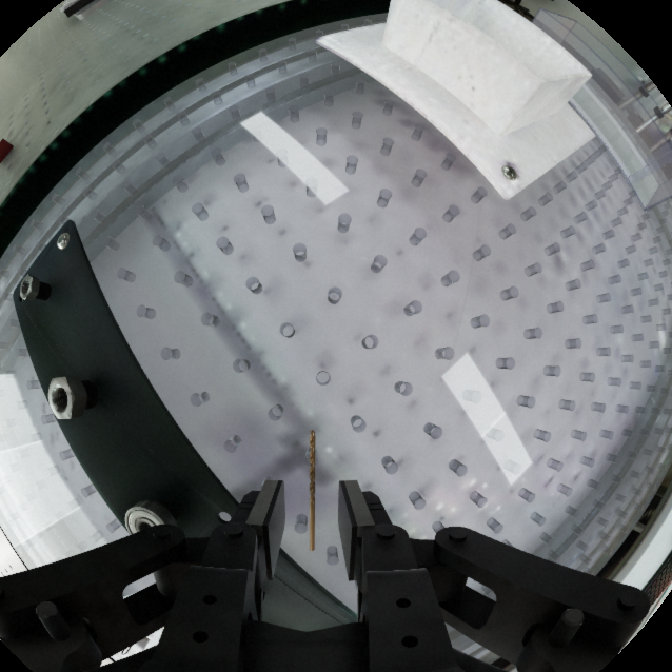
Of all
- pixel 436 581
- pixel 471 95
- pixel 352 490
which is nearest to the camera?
pixel 436 581

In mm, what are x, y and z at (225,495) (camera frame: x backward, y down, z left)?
(-110, 70, 47)

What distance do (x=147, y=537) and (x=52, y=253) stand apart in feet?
0.551

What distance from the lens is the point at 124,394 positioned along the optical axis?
0.110 metres

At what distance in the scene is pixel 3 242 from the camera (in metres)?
0.119

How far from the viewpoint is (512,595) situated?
0.120ft

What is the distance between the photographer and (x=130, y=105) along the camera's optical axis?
5.18 inches

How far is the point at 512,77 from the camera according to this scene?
0.094 meters

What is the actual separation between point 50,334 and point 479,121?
0.279 m

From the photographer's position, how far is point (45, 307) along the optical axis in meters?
0.109

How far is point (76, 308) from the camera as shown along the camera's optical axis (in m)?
0.111

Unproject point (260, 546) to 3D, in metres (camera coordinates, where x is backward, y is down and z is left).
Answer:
(-0.064, 0.057, 0.020)

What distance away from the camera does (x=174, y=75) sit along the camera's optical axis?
0.134m

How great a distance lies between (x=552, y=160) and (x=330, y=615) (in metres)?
0.302

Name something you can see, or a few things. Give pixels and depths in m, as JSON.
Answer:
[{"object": "white square box", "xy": [455, 68], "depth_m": 0.117}, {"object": "medium metal ring", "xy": [58, 409], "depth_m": 0.087}]

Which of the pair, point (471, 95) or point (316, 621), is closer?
point (316, 621)

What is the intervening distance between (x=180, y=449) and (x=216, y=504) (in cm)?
2.9

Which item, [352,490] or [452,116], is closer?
[352,490]
